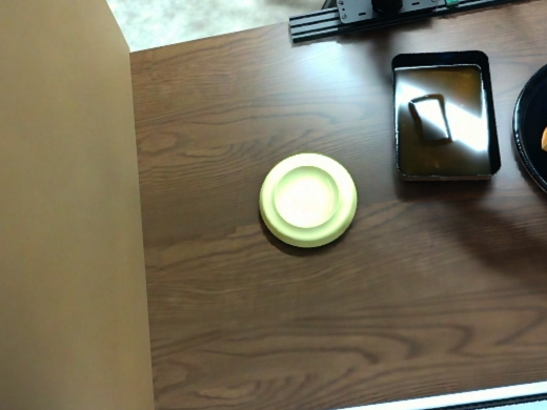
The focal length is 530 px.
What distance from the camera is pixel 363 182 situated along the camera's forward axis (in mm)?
1027

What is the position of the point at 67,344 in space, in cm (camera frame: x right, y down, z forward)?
(-24.3, 16.5, 62.4)

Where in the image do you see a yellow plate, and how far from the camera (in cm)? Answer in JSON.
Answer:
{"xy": [301, 183], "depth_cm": 99.9}

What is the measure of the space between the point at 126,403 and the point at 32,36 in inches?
20.89

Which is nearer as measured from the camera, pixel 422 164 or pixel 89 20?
pixel 89 20

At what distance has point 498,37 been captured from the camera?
1098mm

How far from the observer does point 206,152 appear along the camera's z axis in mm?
1088

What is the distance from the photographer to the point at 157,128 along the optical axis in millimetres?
1120

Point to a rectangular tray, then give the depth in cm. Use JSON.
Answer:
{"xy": [437, 115], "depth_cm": 104.4}

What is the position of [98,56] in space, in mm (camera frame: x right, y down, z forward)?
(-311, -264, 941)

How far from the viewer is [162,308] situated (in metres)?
0.99

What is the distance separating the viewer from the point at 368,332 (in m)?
0.93

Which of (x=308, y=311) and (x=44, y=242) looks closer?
(x=44, y=242)

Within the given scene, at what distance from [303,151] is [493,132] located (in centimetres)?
35.7

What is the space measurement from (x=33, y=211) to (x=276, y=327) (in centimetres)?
49.9

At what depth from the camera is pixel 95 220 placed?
783 mm

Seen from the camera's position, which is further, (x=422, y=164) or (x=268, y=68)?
(x=268, y=68)

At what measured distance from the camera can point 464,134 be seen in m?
1.03

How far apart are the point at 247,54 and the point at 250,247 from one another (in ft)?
1.43
